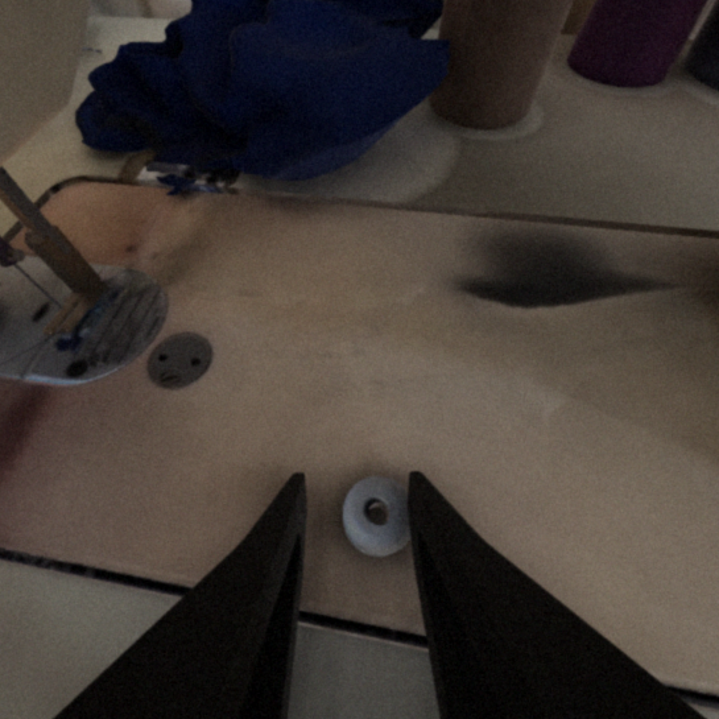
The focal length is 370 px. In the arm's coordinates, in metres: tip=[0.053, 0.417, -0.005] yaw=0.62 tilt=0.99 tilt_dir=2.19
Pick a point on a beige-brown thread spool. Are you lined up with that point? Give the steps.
Beige-brown thread spool: at (513, 46)
Going straight down, the gripper lands at: (356, 491)
Offset right in the image ≈ 0.087 m
Offset up in the image ≈ 0.210 m
Image right, in the arm's axes = (cos(yaw), sin(yaw)) = (cos(0.62), sin(0.62)) = (0.814, 0.581)
Image up, in the arm's axes = (-sin(yaw), cos(yaw)) = (-0.581, 0.814)
Move = offset right * image right + offset up * image up = 0.087 * (0.814, 0.581) + 0.210 * (-0.581, 0.814) = (-0.051, 0.221) m
Target = tip + move = (0.053, 0.417) + (-0.051, 0.221) = (0.002, 0.638) m
Distance to move = sqrt((-0.051)^2 + 0.221^2) = 0.227 m
Lined up (within 0.02 m)? 0.227 >= 0.02, so no
